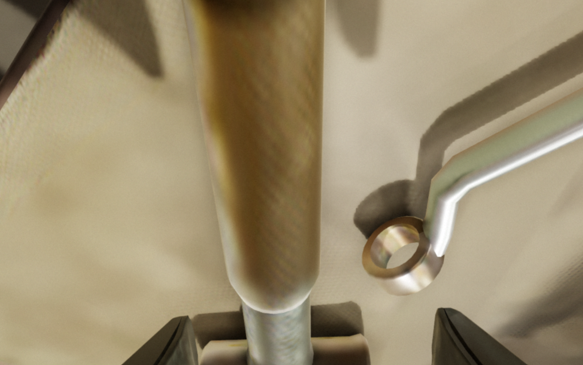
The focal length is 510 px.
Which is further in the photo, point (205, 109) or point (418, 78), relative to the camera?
point (418, 78)

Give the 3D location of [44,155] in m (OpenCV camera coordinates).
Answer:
(-0.068, -0.008, 0.140)

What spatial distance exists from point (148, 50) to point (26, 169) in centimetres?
5.3

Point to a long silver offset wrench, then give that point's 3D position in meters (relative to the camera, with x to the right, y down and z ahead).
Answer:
(430, 256), at (0.039, 0.020, 0.141)

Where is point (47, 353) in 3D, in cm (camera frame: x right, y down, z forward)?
(-9.5, 6.7, 19.7)

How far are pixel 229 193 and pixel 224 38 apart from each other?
0.04 m

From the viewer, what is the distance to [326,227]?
0.16m

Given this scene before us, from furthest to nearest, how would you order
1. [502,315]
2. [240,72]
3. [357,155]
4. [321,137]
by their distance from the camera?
[502,315] > [357,155] > [321,137] > [240,72]

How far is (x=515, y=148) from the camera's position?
0.12m

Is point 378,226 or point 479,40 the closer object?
point 479,40

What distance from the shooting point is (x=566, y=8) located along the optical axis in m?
0.12

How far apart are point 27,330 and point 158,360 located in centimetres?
13.6

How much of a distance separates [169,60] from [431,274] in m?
0.09

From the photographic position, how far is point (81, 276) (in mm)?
170

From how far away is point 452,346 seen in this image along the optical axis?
0.08 metres

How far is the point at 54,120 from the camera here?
13.3 centimetres

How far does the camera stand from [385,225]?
0.16m

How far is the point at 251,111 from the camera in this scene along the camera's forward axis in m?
0.10
